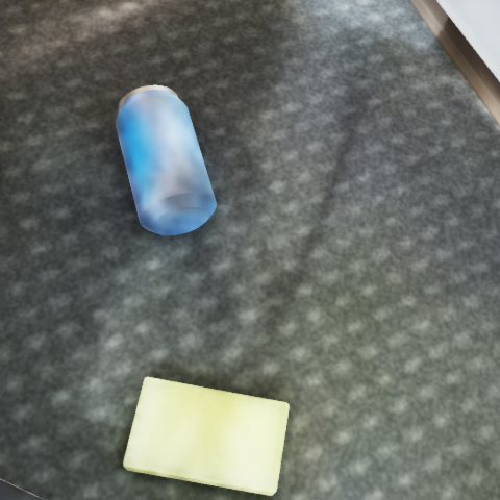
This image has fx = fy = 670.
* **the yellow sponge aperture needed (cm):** 6.9
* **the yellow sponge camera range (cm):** 50.0
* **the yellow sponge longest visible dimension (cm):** 11.3
